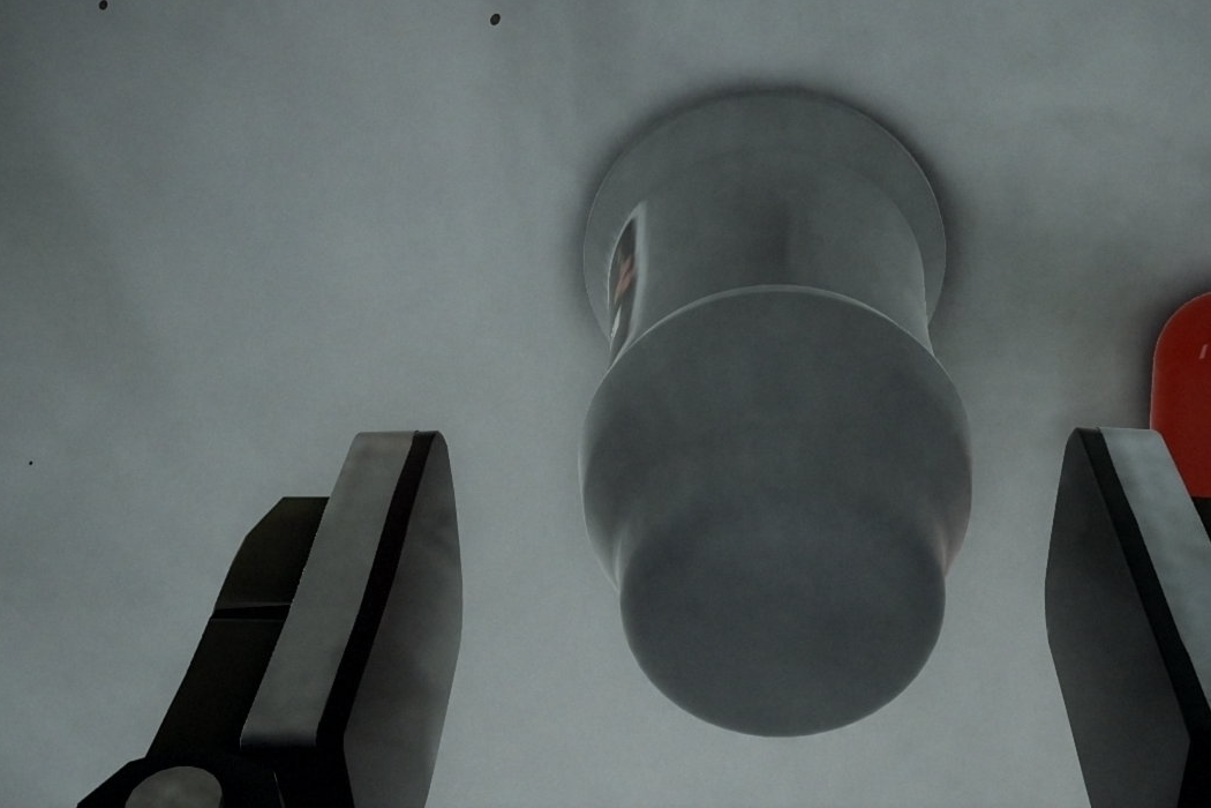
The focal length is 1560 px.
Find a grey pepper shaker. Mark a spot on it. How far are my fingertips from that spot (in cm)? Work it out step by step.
Where the fingertips would meet: at (754, 505), depth ~ 13.4 cm
Grey pepper shaker: at (735, 559), depth ~ 12.7 cm
Ahead = object depth - fingertip depth = 12.7 - 13.4 = -0.7 cm
Right of the fingertips ~ -0.2 cm
Down from the fingertips ~ 0.4 cm
Total distance = sqrt(ahead**2 + right**2 + down**2) = sqrt((-0.7)**2 + (-0.2)**2 + 0.4**2) = 0.8 cm
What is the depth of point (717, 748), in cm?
23.7
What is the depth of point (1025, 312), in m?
0.197
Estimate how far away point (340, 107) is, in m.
0.182
